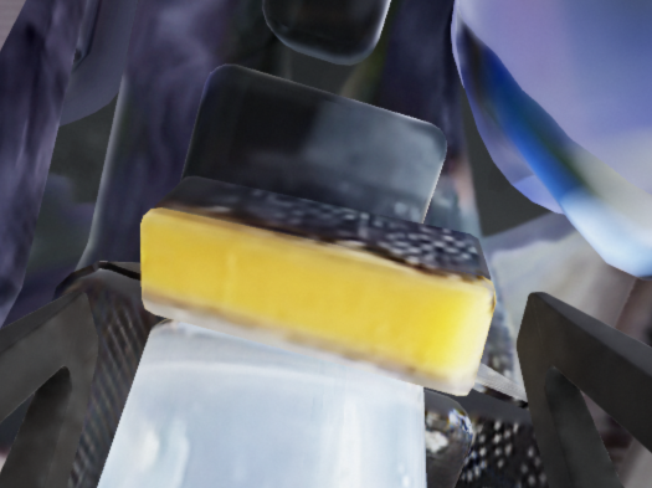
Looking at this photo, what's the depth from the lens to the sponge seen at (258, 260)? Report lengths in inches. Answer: 4.8 in
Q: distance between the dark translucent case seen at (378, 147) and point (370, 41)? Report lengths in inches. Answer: 1.2 in
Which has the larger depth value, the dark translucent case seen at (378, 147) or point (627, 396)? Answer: The dark translucent case seen at (378, 147)
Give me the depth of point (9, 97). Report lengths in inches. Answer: 4.6 in
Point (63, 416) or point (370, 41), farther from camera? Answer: Point (370, 41)
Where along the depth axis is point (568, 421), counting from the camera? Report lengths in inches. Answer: 4.2 in
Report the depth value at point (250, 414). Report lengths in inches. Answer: 4.9 in
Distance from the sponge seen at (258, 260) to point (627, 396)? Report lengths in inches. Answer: 2.7 in
